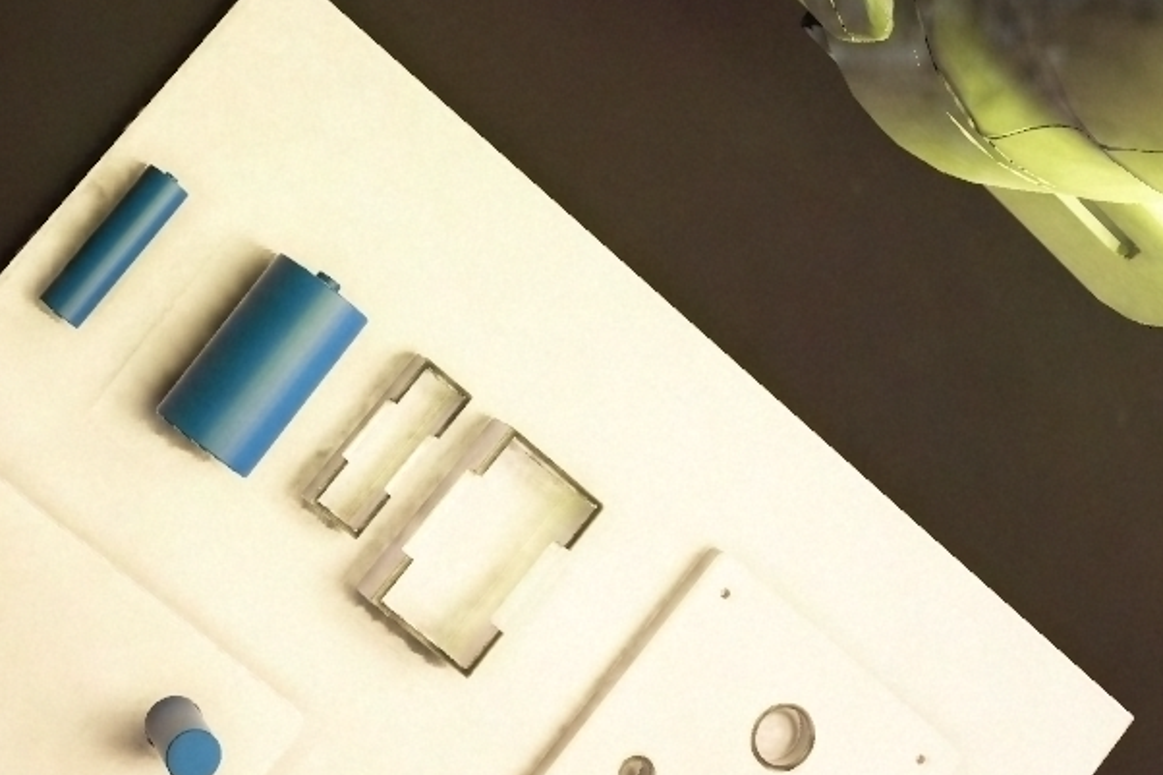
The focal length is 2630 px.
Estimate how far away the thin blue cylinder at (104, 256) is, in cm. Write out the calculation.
Physical size ≈ 5.1 cm
Opposite edges: (56, 314), (172, 176)
Size in the image = √((172 - 56)² + (314 - 176)²) = 180 px
Distance from the camera = focal length · physical size / size in the image = 2630 · 5.1 / 180 = 74.5 cm
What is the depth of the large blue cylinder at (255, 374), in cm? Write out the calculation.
Physical size ≈ 6.2 cm
Opposite edges: (199, 446), (331, 278)
Size in the image = √((331 - 199)² + (446 - 278)²) = 214 px
Distance from the camera = focal length · physical size / size in the image = 2630 · 6.2 / 214 = 76.2 cm
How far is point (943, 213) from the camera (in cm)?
86.0
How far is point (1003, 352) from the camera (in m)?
0.871
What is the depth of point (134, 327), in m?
0.768
